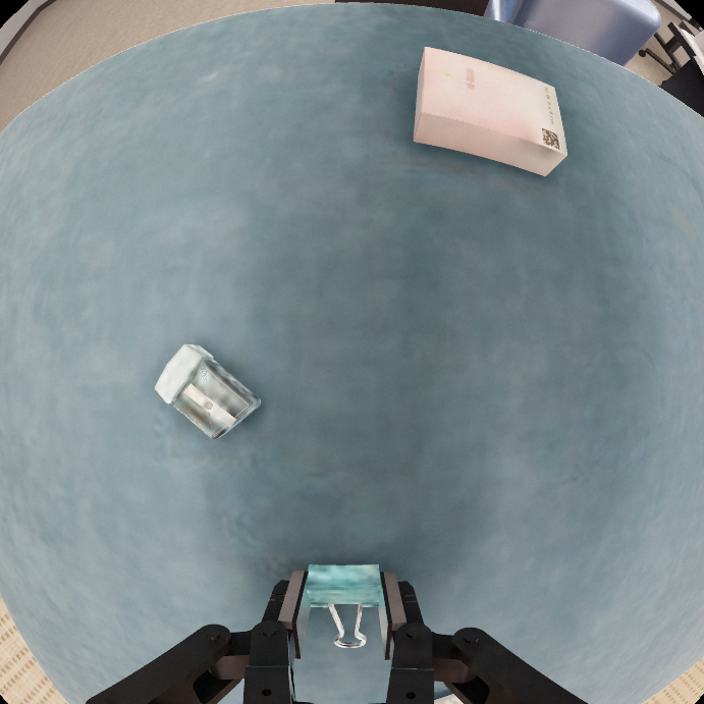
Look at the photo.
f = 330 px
* **depth to the small pencil sharpener at (214, 412):** 12cm
* **range to the binder clip at (341, 591):** 11cm
* **the small pale pink box at (452, 119) z distance from camera:** 11cm
